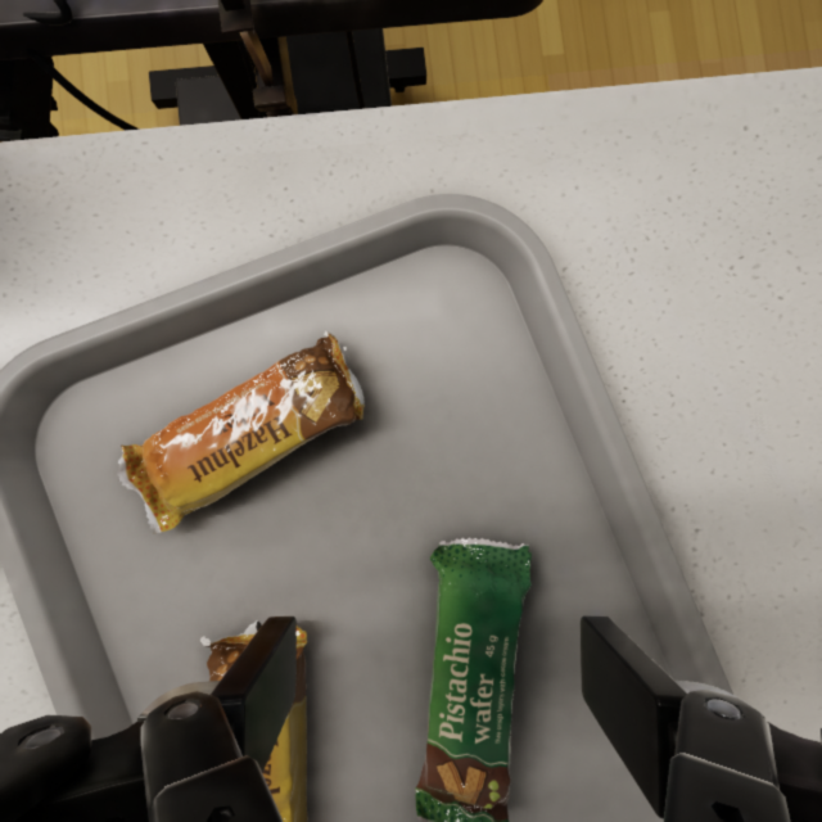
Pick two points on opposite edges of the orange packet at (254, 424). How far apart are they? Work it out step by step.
Real size ≈ 11.8 cm
Edges: (137, 492), (350, 370)
Size in the image = √((350 - 137)² + (492 - 370)²) = 245 px
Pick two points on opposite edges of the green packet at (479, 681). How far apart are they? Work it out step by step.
Real size ≈ 3.9 cm
Edges: (431, 678), (514, 684)
Size in the image = √((514 - 431)² + (684 - 678)²) = 83 px
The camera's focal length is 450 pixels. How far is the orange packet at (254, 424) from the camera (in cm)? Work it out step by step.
Depth = focal length × real size / size in the image = 450 × 11.8 / 245 = 21.7 cm
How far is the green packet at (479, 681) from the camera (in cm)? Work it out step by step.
Depth = focal length × real size / size in the image = 450 × 3.9 / 83 = 21.1 cm
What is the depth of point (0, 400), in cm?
21.7
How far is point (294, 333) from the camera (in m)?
0.24
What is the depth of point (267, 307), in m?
0.24
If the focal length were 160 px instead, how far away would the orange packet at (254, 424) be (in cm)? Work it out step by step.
Depth = focal length × real size / size in the image = 160 × 11.8 / 245 = 7.7 cm
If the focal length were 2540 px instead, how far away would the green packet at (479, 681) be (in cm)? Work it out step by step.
Depth = focal length × real size / size in the image = 2540 × 3.9 / 83 = 119.3 cm
